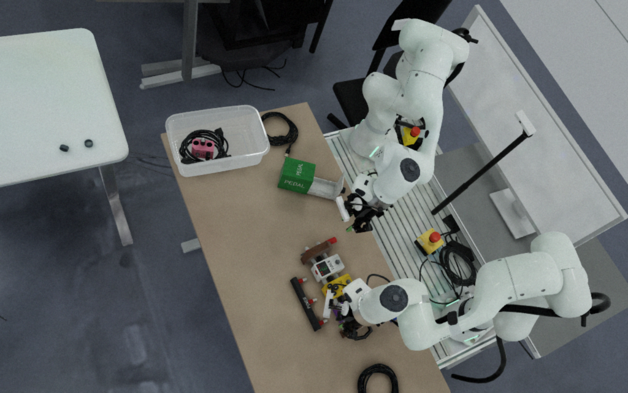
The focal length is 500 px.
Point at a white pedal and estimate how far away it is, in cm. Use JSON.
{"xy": [322, 269], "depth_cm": 166.5}
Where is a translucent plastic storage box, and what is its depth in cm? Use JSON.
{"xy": [240, 137], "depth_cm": 187.1}
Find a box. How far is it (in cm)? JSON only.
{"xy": [298, 174], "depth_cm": 174.7}
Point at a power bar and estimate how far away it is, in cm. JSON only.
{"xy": [310, 311], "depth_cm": 161.9}
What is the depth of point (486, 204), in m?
2.136
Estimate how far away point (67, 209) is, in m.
2.465
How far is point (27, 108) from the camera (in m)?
1.735
